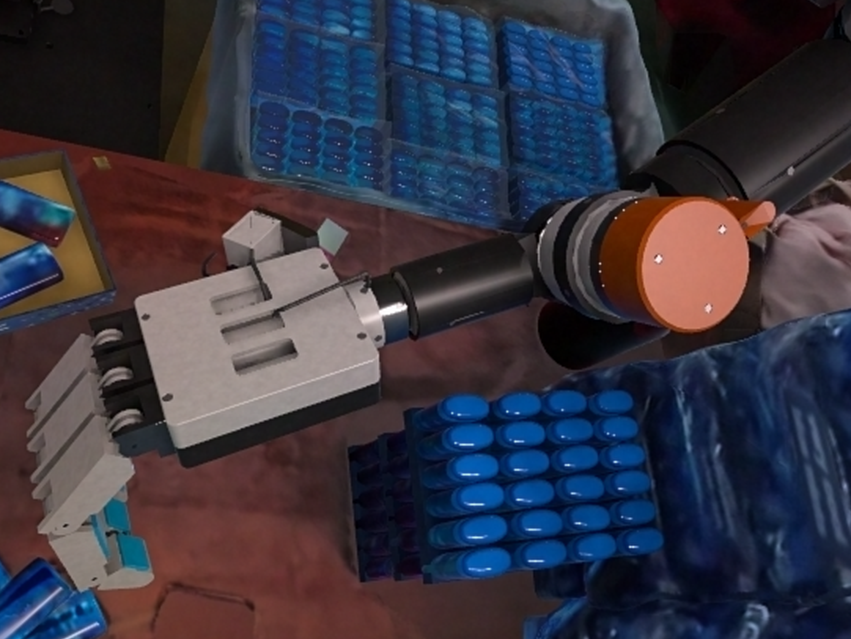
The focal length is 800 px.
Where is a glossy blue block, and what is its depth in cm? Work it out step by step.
Position in the image: (40, 271)
Opposite edges: (4, 256), (23, 298)
Apparent span = sqrt((23 - 4)**2 + (298 - 256)**2) = 46 px
Actual span ~ 3.6 cm
Depth = focal length * actual span / apparent span = 800 * 3.6 / 46 = 62.6 cm
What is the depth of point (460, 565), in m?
0.501
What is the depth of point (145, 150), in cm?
108.7
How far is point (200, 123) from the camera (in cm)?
109.7
